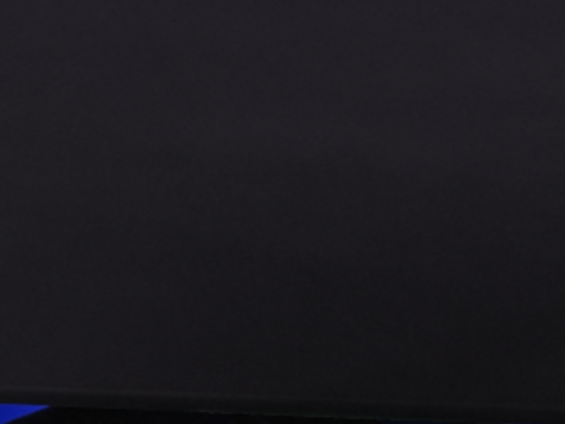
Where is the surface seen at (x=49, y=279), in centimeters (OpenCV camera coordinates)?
(-1.3, 0.4, 9.0)

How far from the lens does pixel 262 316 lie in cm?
8.7

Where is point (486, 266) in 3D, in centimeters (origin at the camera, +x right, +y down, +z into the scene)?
(1.0, 0.3, 8.5)

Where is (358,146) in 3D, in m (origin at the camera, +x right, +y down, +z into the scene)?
(0.004, -0.003, 0.086)

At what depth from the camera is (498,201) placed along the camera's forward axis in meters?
0.084

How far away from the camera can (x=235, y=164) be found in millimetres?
87

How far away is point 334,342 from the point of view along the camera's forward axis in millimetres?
87

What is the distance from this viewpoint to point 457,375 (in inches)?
3.37

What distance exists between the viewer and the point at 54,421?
10.3 cm

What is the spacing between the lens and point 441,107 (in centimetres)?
8.5

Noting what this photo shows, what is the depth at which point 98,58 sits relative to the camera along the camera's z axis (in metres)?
0.088

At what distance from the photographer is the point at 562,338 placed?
0.277 feet
